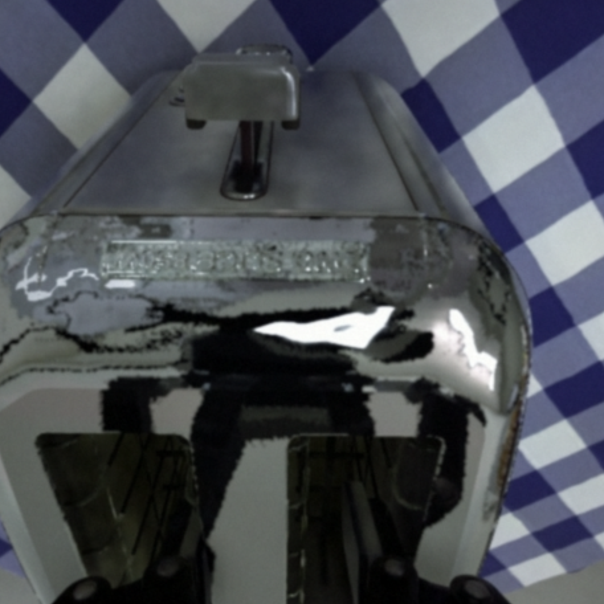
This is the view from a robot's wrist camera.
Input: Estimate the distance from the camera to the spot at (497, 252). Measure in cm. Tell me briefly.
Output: Maybe 10.7 cm.
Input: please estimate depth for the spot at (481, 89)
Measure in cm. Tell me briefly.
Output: Roughly 24.2 cm from the viewpoint.
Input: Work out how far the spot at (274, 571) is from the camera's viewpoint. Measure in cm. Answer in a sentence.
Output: The camera is 13.7 cm from the spot at (274, 571).
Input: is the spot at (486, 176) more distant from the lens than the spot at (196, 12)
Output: yes
